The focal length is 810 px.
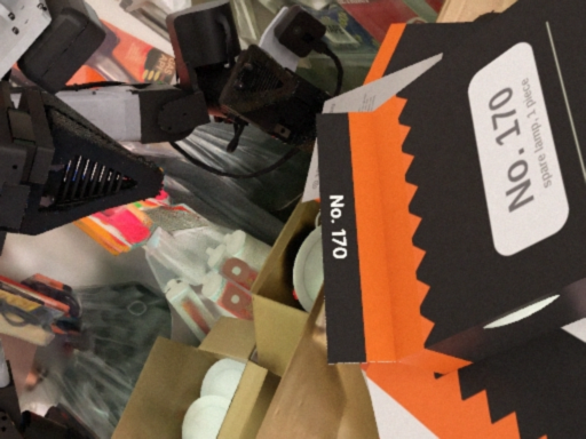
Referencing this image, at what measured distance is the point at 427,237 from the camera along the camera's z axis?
0.473 m

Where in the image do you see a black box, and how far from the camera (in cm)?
(428,40), 70.5 cm

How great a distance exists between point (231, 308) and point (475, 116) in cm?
103.1

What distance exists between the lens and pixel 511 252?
418 millimetres

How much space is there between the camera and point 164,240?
143.5cm

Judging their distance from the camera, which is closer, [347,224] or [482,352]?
[482,352]

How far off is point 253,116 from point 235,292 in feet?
2.195

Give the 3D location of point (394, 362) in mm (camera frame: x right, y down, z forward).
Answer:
(65, 93, 525)

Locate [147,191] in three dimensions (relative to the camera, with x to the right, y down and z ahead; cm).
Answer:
(-8.4, -1.6, 46.9)

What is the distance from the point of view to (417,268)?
0.473 meters

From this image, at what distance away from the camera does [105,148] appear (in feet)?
1.432

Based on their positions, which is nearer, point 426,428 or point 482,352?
point 482,352

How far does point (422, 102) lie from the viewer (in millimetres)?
514

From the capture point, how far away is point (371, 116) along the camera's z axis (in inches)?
21.81

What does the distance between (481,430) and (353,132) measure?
0.210m

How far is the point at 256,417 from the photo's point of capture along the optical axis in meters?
1.329

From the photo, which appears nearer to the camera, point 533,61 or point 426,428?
point 533,61

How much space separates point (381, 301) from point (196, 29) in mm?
491
